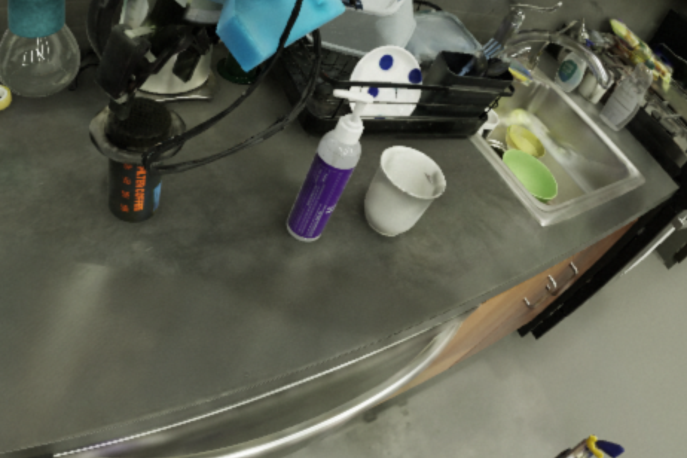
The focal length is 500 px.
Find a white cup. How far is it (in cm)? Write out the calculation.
Location: (399, 168)
Endpoints: (368, 222), (427, 156)
Apparent size = √((427 − 368)² + (222 − 156)²) = 89 px
Actual size ≈ 12.0 cm
Distance = focal length × actual size / apparent size = 500 × 12.0 / 89 = 67.4 cm
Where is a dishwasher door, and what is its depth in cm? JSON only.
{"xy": [213, 457], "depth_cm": 48.9}
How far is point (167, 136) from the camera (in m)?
0.504
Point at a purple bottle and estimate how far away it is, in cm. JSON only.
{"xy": [305, 217], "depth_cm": 59.2}
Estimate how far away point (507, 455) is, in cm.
136.7
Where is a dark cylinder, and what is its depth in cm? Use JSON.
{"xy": [144, 192], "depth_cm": 54.5}
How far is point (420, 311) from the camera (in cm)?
59.4
